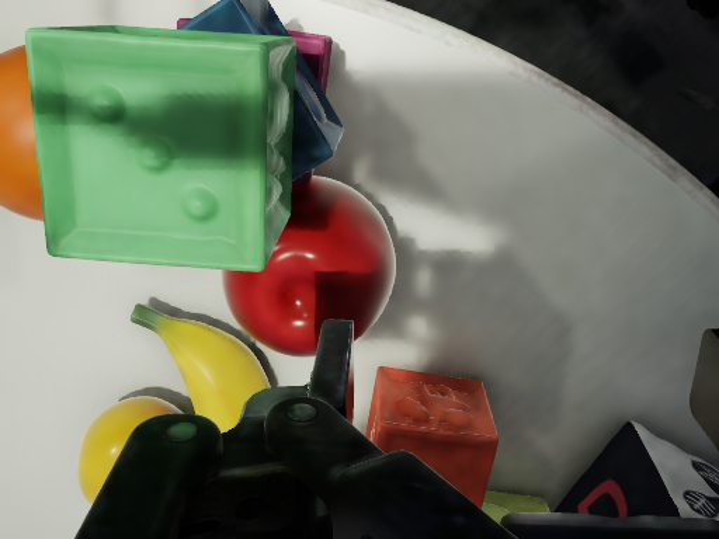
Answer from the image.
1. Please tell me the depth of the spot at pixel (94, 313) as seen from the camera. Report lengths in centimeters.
Around 35.2 centimeters.
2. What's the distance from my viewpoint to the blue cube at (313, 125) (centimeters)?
It's 21.3 centimeters away.
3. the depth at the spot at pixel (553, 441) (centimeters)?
That's 36.8 centimeters.
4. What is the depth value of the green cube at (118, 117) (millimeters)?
Maybe 164 millimeters.
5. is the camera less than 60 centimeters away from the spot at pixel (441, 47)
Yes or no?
yes
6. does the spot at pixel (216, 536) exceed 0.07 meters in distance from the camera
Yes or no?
yes
